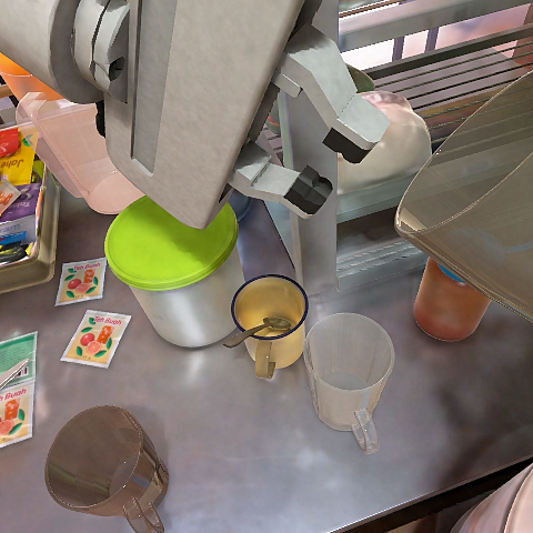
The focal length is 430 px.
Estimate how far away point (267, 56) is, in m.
0.144
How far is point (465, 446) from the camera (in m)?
0.418
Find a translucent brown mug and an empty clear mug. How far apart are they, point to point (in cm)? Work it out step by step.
Translucent brown mug: at (116, 465), depth: about 43.1 cm
Empty clear mug: at (355, 353), depth: about 43.7 cm
Offset across the image: about 26.9 cm
Depth offset = 43.7 - 43.1 = 0.6 cm
Straight-line distance = sqrt(offset across the image^2 + depth offset^2) = sqrt(26.9^2 + 0.6^2) = 26.9 cm
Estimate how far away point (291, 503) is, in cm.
40.6
